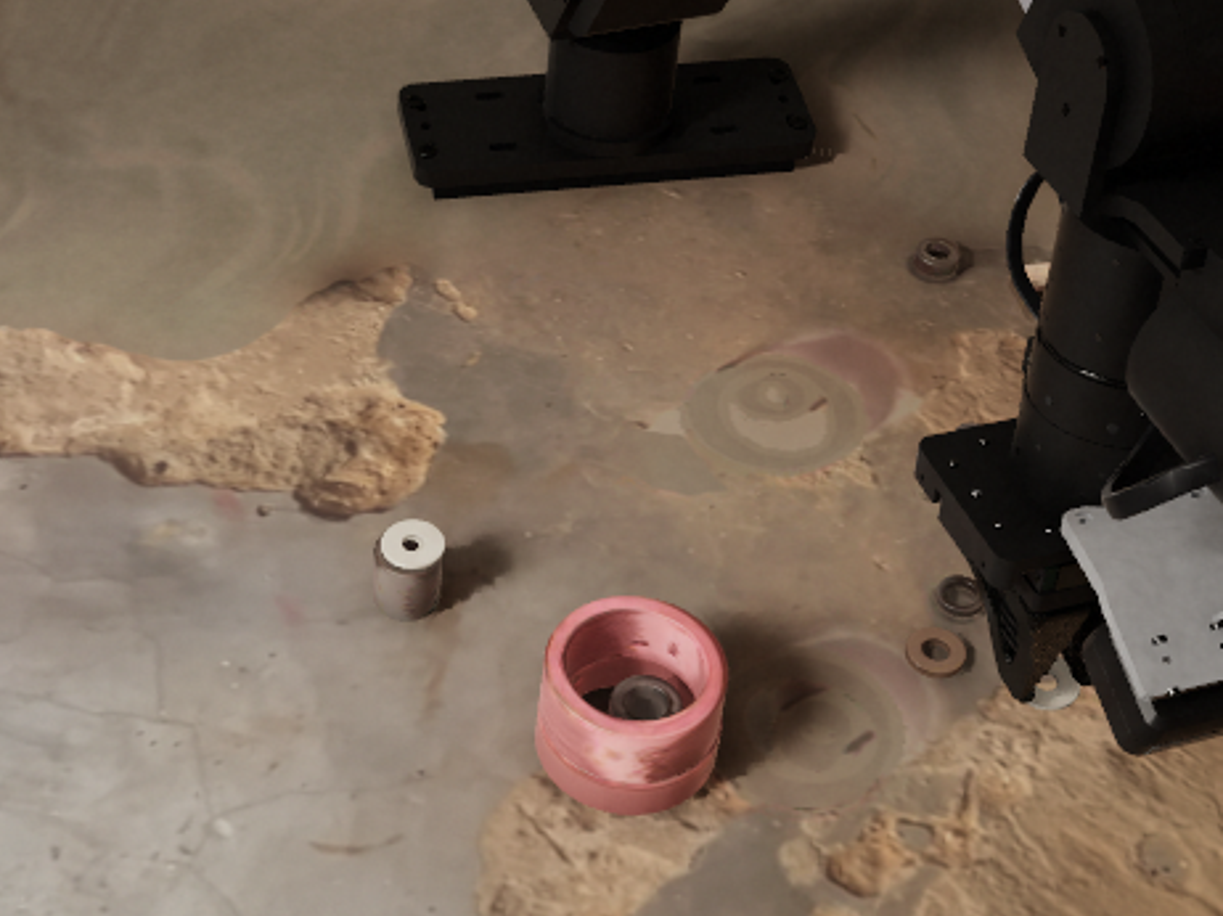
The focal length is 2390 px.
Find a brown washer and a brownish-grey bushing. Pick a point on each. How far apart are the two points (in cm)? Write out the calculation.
Brown washer: pixel (925, 634), depth ~ 97.8 cm
Brownish-grey bushing: pixel (416, 599), depth ~ 97.3 cm
Offset in the image plane ~ 20.9 cm
Depth offset = 97.8 - 97.3 = 0.5 cm
Total distance = sqrt(offset in the image plane**2 + depth offset**2) = sqrt(20.9**2 + 0.5**2) = 20.9 cm
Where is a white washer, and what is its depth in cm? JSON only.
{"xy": [435, 546], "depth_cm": 96.6}
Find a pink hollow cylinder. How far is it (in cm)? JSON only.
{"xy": [575, 782], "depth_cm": 91.7}
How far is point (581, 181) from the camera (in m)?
1.166
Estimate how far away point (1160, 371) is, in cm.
68.3
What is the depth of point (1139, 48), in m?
0.652
